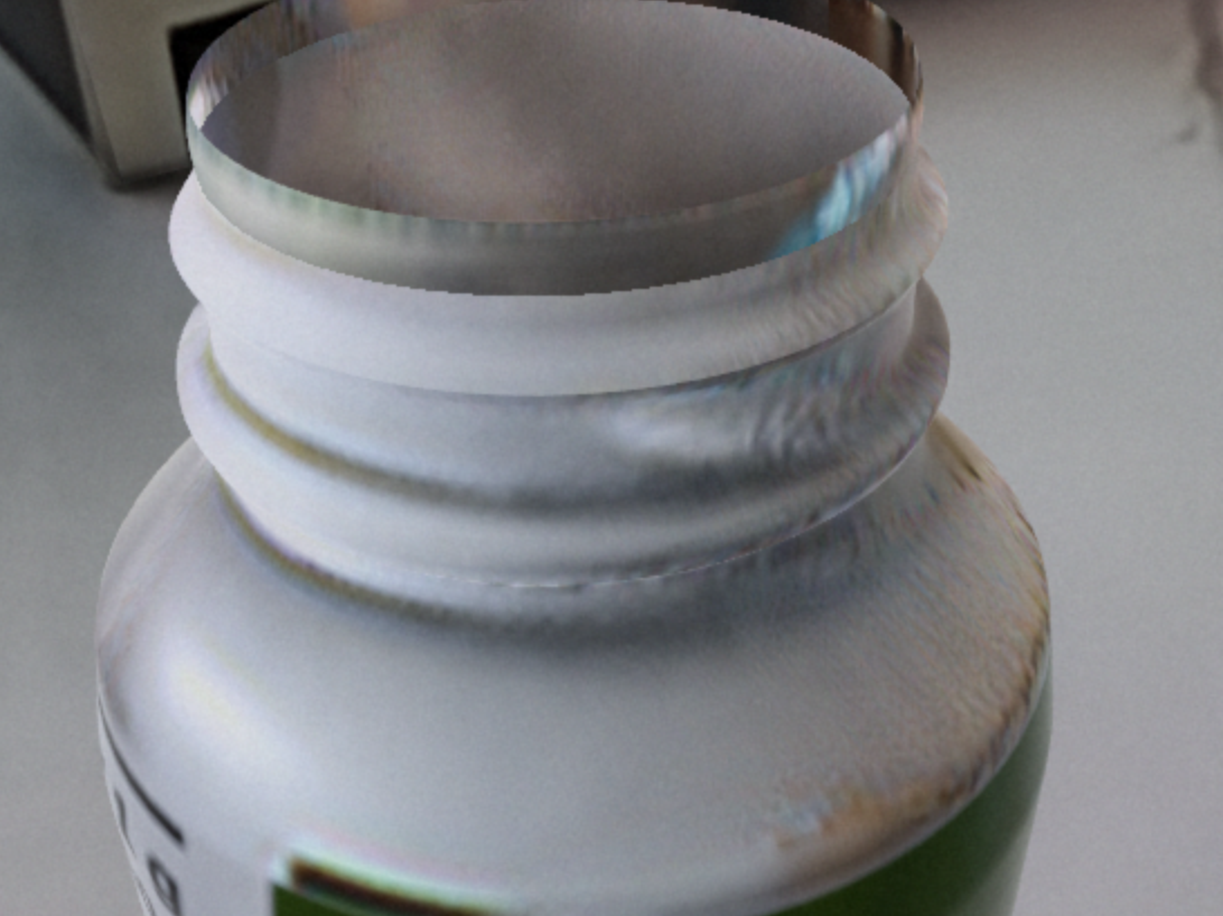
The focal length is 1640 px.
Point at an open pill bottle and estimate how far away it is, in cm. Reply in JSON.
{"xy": [446, 825], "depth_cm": 6.6}
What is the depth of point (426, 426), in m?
0.062
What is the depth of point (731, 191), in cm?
8.5
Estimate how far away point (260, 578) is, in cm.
7.2
